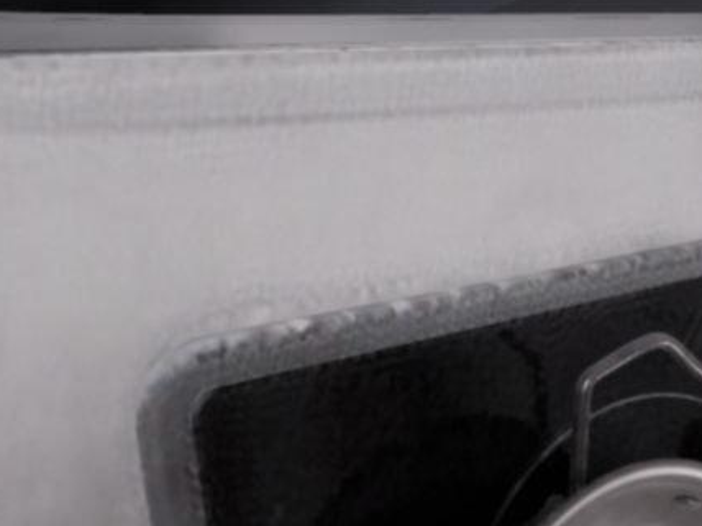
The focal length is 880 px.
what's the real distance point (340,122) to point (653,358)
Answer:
89 mm
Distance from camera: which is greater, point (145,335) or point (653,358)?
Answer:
Point (653,358) is the farther one.
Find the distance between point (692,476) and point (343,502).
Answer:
Roughly 64 mm in a straight line.
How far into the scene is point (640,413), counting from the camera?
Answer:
About 192 mm.
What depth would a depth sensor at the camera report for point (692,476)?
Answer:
Point (692,476) sits about 160 mm away.
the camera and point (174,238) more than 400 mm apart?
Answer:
nope
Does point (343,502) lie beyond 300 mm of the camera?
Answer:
nope
